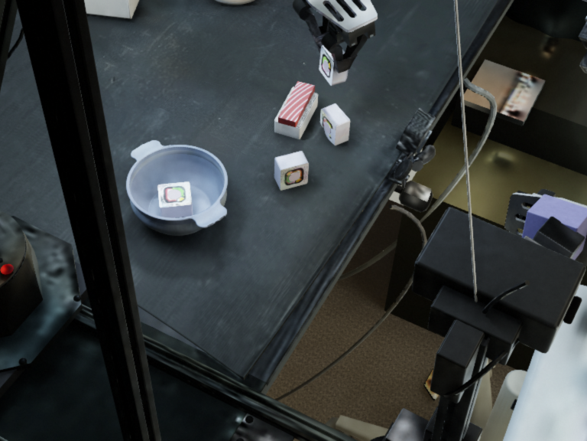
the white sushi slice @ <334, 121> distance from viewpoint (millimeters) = 1179
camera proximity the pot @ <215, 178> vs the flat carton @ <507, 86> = pot
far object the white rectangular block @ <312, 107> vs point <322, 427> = white rectangular block @ <312, 107>
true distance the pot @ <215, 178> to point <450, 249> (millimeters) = 577
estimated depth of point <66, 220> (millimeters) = 1113
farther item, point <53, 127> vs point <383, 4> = point <383, 4>
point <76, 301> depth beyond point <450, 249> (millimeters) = 401
